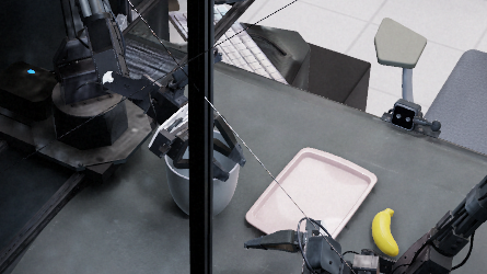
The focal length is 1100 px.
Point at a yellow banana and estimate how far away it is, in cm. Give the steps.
Position in the image: (384, 224)
Opposite edges: (381, 211), (386, 254)
Span in the image = sqrt((386 - 381)^2 + (254 - 211)^2) = 43 px
True span: about 7.4 cm
Depth = focal length * true span / span in the image = 1100 * 7.4 / 43 = 189.3 cm
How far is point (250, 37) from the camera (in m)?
2.62
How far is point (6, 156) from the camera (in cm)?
193.5
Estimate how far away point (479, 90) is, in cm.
259.9
